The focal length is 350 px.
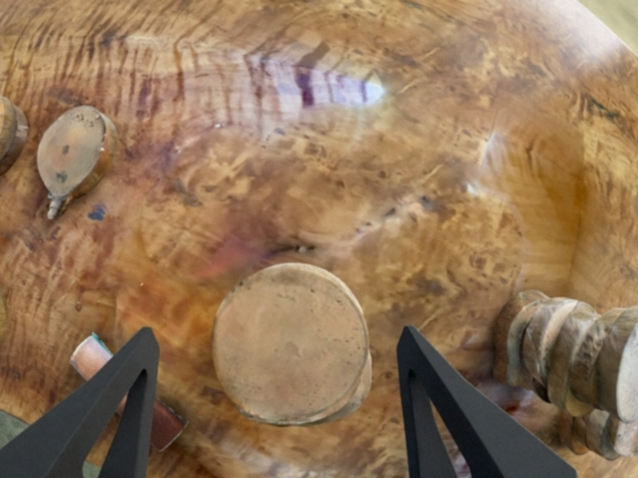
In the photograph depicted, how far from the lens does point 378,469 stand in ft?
0.818

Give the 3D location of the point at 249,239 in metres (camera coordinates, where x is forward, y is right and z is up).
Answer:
(0.251, -0.050, 0.000)

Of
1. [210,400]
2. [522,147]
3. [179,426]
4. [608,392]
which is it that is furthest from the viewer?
[522,147]

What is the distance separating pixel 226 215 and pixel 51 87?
0.724ft

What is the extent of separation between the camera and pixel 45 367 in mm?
229

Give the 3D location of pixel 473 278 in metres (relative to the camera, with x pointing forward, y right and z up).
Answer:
(0.264, 0.124, -0.030)

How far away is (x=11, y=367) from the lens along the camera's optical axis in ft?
0.737

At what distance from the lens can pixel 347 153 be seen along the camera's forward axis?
0.261 meters

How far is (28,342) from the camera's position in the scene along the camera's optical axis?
22.9 cm

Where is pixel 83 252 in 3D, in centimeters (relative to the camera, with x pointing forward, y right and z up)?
(23.9, -18.7, -0.8)

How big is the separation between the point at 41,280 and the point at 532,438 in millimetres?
333

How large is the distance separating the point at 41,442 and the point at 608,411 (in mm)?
277

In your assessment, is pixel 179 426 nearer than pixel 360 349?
No

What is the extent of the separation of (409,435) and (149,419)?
0.091 metres

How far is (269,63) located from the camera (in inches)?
10.25

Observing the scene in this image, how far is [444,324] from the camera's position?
260mm

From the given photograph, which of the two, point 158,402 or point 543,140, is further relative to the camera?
point 543,140

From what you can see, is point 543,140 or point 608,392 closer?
point 608,392

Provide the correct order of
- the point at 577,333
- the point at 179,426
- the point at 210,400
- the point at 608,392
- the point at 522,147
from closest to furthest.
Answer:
1. the point at 608,392
2. the point at 577,333
3. the point at 179,426
4. the point at 210,400
5. the point at 522,147

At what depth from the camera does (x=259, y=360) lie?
5.88 inches

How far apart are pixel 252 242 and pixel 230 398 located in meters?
0.126

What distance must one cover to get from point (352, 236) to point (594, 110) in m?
0.313

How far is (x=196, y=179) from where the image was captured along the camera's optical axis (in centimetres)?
25.0
